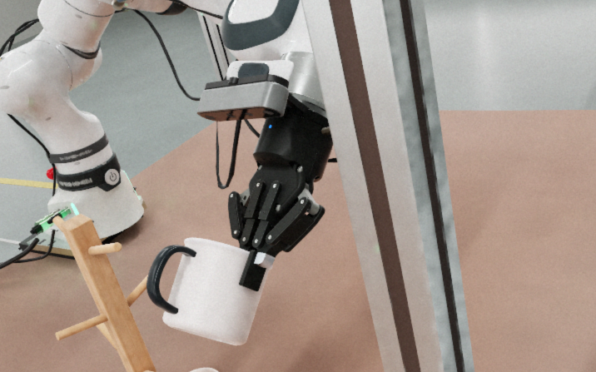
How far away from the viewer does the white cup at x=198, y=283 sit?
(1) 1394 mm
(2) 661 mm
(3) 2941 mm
2
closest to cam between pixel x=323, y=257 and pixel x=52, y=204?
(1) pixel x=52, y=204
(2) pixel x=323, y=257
2
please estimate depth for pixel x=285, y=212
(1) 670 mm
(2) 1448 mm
1
